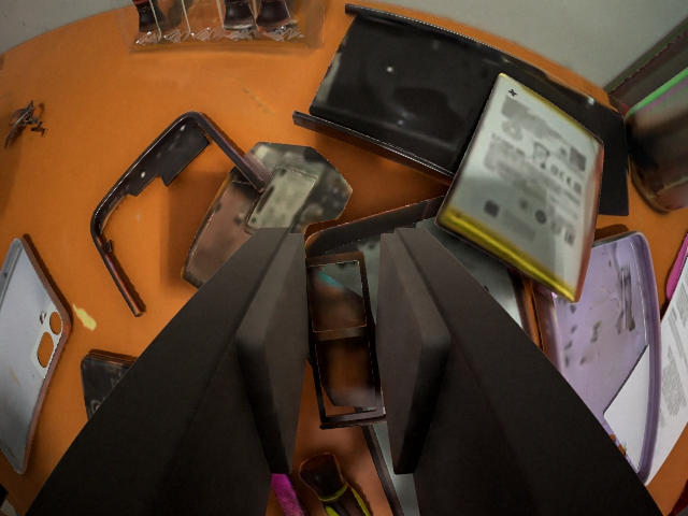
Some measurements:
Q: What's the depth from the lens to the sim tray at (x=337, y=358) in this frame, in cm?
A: 6.9
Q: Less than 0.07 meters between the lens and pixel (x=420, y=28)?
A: no
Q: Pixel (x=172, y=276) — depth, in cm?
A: 12.0
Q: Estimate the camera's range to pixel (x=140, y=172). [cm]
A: 12.1
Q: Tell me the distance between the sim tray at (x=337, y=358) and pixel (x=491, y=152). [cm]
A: 10.2
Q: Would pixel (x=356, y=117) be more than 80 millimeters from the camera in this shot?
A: yes
